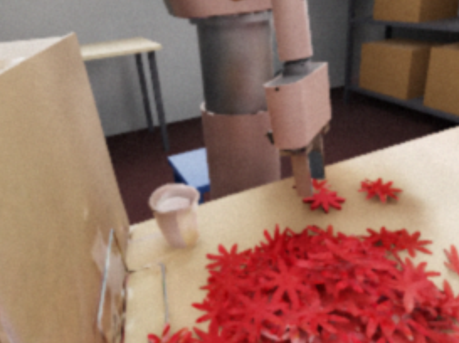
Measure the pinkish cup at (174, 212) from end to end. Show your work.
Physical size ≈ 9.1 cm
Opposite edges: (174, 183), (174, 247)
Size in pixels = 247 - 183 = 64 px
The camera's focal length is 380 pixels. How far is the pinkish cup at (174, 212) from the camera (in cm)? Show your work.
Depth = focal length · physical size / size in pixels = 380 · 9.1 / 64 = 54.0 cm
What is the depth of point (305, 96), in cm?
46.3
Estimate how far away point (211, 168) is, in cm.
88.1
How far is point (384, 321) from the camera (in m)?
0.371
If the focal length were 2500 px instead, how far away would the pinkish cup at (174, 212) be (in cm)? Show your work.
Depth = focal length · physical size / size in pixels = 2500 · 9.1 / 64 = 355.5 cm
